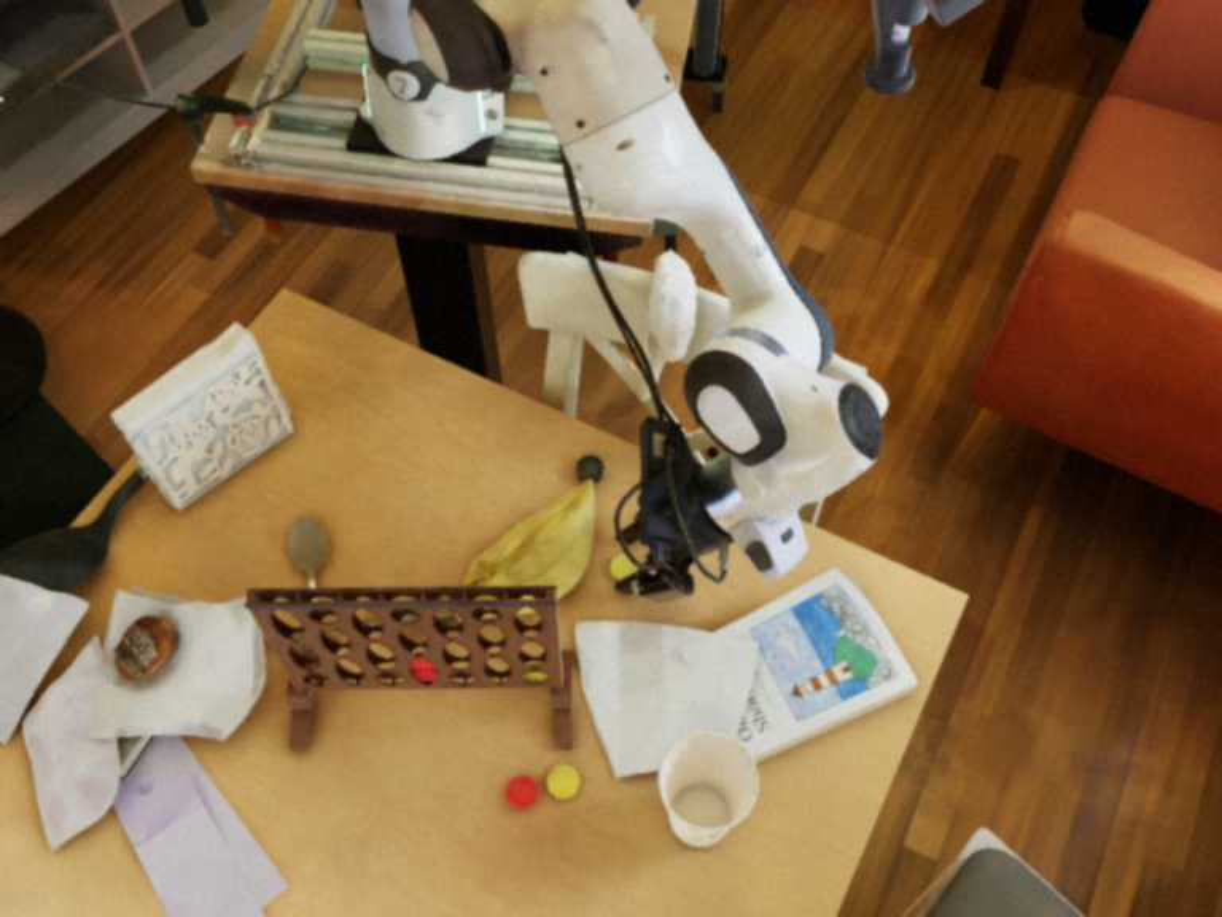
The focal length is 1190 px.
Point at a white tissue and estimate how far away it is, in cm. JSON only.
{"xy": [657, 685], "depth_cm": 119.4}
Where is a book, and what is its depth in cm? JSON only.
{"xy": [847, 653], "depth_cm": 120.6}
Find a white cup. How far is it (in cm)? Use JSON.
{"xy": [697, 809], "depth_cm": 114.1}
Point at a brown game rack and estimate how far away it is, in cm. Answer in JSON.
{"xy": [371, 675], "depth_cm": 113.2}
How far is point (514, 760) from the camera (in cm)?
117.4
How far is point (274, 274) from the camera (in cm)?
249.2
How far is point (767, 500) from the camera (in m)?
1.092
